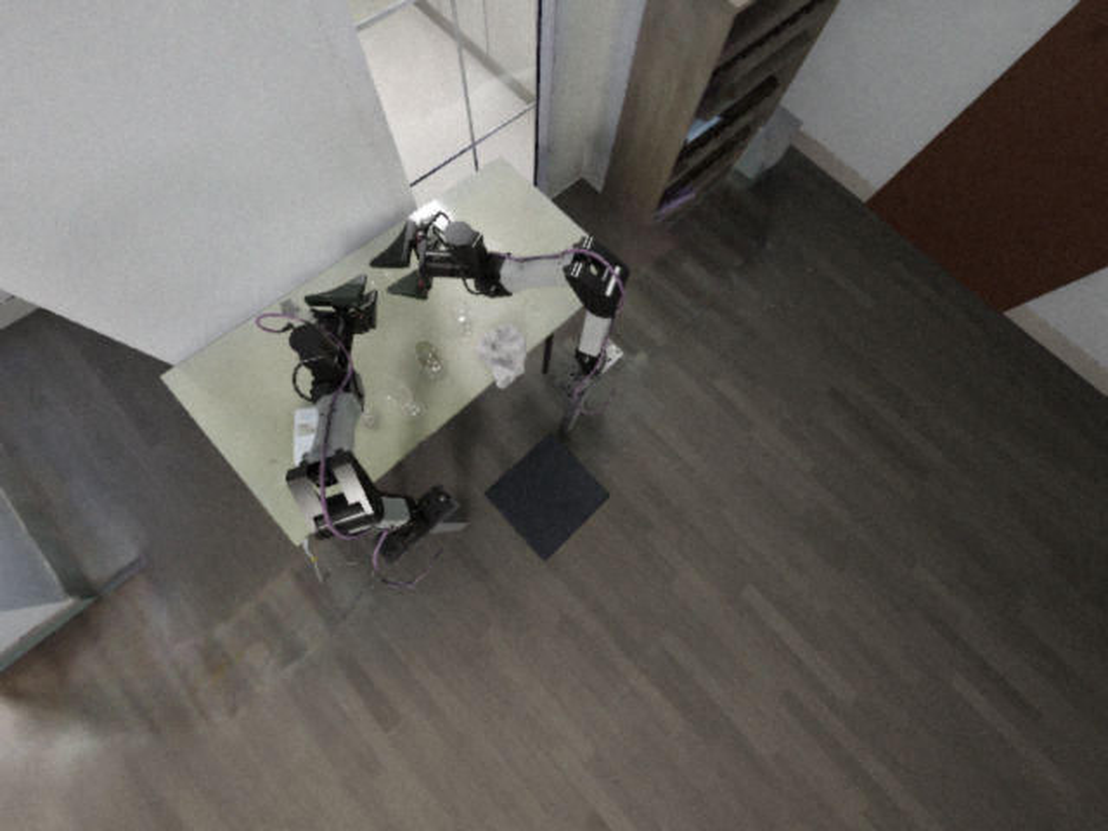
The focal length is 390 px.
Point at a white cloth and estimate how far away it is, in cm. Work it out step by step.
Pixel: (499, 348)
Edges: (490, 331), (520, 375)
Size in pixels = √((520 - 490)² + (375 - 331)²) = 53 px
Physical size ≈ 14.5 cm
Distance from the camera = focal length · physical size / size in pixels = 390 · 14.5 / 53 = 106.7 cm
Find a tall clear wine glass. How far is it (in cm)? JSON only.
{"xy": [412, 411], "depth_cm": 103.8}
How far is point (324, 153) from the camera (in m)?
0.922
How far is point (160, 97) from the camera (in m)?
0.668
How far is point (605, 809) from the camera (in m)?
1.466
